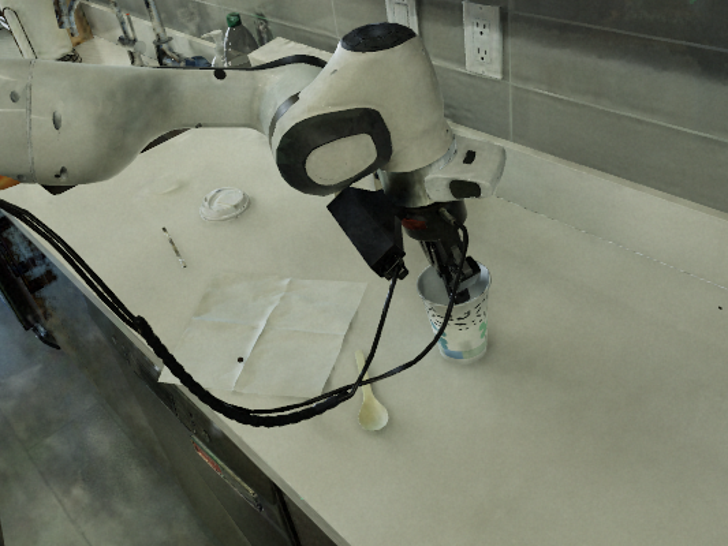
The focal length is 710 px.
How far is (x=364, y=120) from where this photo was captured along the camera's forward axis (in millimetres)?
656

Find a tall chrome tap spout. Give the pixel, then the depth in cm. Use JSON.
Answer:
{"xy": [161, 34], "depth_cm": 172.8}

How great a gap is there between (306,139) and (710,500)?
540mm

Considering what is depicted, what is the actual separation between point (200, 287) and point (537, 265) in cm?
52.2

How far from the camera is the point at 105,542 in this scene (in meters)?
1.778

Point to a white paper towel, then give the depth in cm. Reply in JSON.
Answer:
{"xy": [283, 331], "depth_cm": 100.7}

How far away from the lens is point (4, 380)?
2.313 meters

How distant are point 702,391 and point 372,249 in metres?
0.431

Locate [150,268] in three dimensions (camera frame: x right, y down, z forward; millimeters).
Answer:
(-360, -8, 1187)

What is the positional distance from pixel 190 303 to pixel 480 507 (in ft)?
1.829

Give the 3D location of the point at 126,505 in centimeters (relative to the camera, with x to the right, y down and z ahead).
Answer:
(-63.1, 61.8, 185.7)

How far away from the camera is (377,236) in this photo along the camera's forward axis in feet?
2.376

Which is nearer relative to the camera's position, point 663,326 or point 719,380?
point 719,380

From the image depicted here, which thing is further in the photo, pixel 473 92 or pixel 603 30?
pixel 473 92

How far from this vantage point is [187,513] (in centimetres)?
181.2

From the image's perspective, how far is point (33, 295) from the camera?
2.044m

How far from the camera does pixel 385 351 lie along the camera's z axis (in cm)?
95.6

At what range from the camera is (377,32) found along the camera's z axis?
26.05 inches

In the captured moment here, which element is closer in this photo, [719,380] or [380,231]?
[380,231]
